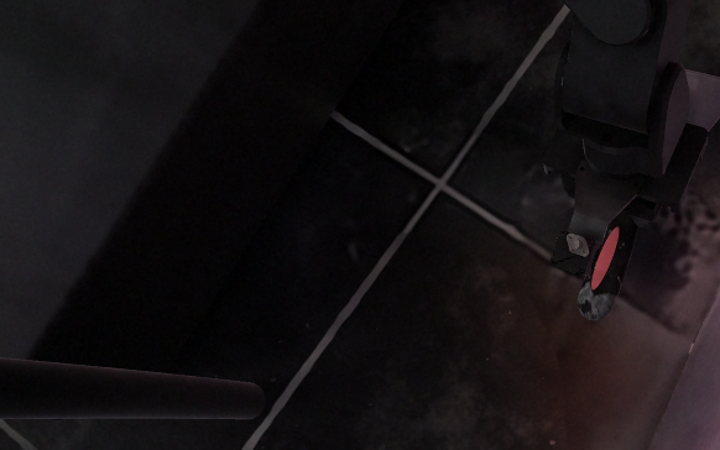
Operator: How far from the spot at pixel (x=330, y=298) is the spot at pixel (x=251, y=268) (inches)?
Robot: approximately 3.1 inches
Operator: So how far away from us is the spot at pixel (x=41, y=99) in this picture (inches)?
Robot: approximately 31.0 inches
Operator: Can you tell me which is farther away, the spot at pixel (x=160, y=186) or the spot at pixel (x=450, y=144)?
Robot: the spot at pixel (x=450, y=144)
